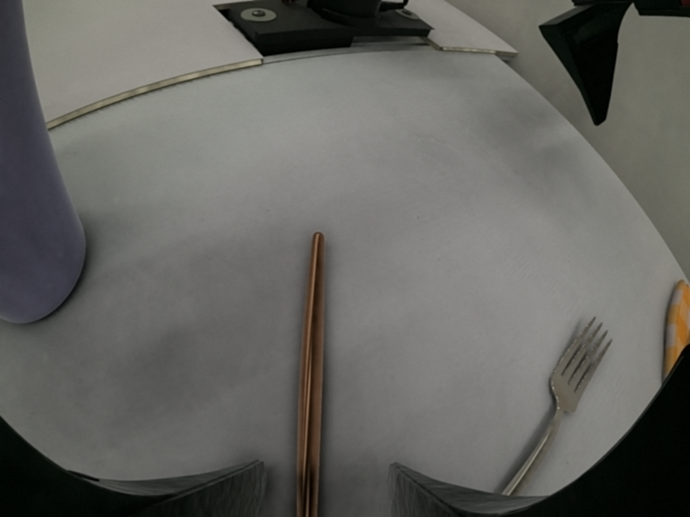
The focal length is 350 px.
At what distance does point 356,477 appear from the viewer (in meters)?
0.12

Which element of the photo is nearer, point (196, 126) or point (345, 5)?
point (196, 126)

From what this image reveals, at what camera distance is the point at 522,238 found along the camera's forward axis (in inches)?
8.16

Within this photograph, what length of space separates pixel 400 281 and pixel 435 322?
2.6 centimetres

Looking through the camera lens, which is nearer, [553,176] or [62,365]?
[62,365]

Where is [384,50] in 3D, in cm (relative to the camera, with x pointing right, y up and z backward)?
(3.7, 19.9, -29.0)

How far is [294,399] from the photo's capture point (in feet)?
0.42

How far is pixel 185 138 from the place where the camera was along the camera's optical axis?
0.18 meters

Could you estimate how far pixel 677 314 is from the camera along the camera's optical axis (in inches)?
8.28

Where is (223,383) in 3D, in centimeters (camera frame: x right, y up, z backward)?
(-4.7, -4.8, -12.3)

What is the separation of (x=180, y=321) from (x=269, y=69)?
0.19 m

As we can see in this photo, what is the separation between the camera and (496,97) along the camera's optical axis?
304mm

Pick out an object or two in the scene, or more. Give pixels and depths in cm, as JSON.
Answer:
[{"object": "copper spoon", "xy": [314, 345], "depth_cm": 13.2}, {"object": "silver utensil", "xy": [571, 399], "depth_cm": 15.5}]

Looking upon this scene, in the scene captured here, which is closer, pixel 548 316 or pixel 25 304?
pixel 25 304

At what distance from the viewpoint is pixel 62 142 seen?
153 millimetres

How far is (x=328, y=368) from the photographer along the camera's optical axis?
137mm

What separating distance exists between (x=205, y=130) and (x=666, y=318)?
0.41m

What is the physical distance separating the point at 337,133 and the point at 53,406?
0.689 feet
